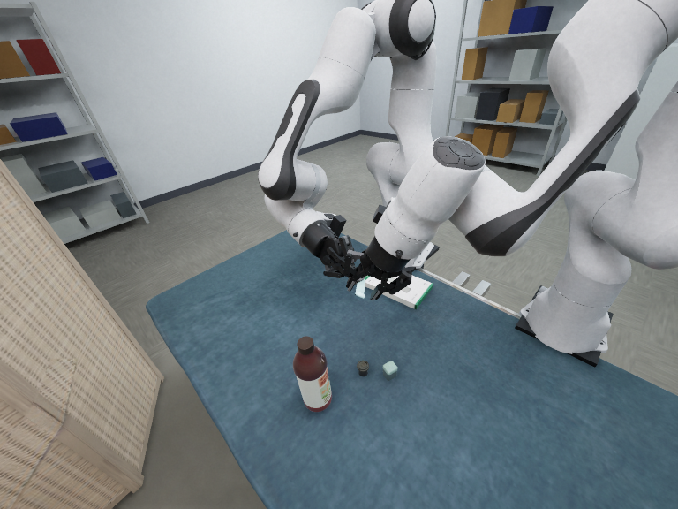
<question>Which is nearer to us in this shot, the point at (514, 228) or the brown bottle near (314, 368)? Format: JSON</question>
<answer>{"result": "point at (514, 228)"}</answer>
<question>what depth is the point at (562, 154) at
[millimeters] Format: JSON</question>
<answer>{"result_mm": 372}</answer>
<question>please estimate depth for the point at (126, 391)
[millimeters] Format: JSON</question>
<answer>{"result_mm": 1216}</answer>
<question>dist the brown bottle near (314, 368) to the point at (486, 271)? [millimeters] Format: JSON</question>
<answer>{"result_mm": 1892}</answer>
<question>Give the depth of the point at (622, 214) relative to the camera. [millimeters] Format: JSON</question>
<answer>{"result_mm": 491}</answer>
<question>Depth of the point at (486, 271) from the viewer? [millimeters] Format: JSON</question>
<answer>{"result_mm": 2057}</answer>
